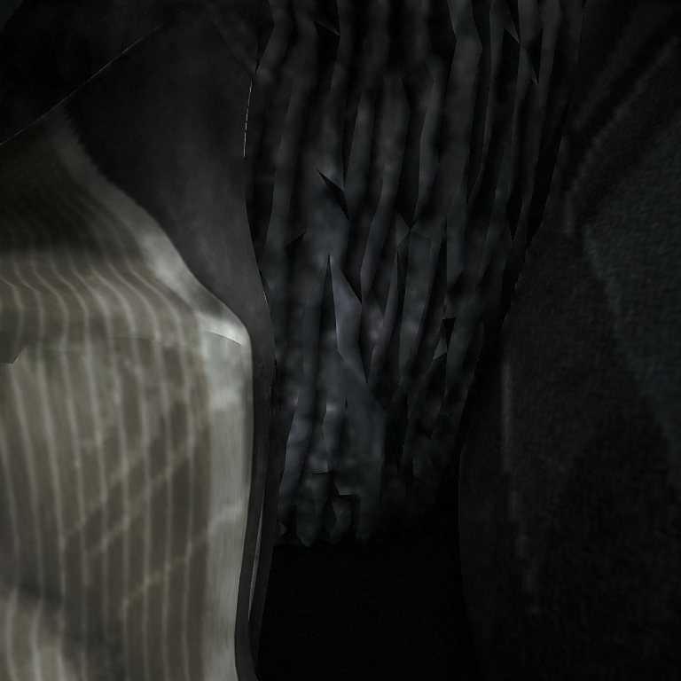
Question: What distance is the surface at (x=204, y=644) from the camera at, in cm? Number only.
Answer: 15.2

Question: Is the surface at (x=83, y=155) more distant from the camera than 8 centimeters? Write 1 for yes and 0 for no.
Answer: 1

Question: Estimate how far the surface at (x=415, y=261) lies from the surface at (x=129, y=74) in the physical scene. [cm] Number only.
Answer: 10.8

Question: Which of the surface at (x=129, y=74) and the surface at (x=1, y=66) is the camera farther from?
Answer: surface at (x=1, y=66)

